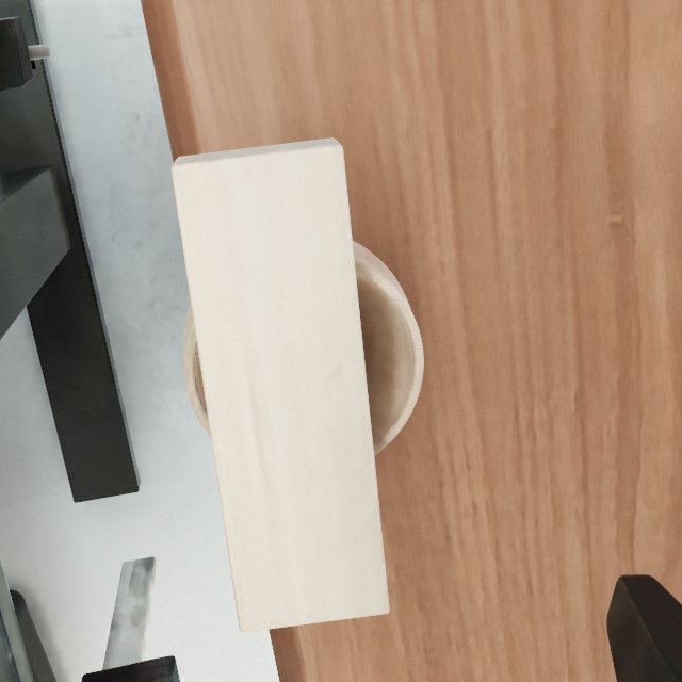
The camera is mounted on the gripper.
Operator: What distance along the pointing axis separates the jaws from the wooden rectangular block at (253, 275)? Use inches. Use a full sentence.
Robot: Along the gripper's pointing direction, the wooden rectangular block at (253, 275) lies ahead of the fingertips by 2.3in.
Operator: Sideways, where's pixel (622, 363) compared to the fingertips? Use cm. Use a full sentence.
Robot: Seen from the wrist camera, pixel (622, 363) is offset from the fingertips by 9.3cm right.
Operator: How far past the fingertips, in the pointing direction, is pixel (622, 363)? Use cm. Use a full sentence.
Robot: The along-axis distance from the fingertips to pixel (622, 363) works out to 13.1cm.
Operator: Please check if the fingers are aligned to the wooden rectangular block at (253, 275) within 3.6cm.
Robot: yes
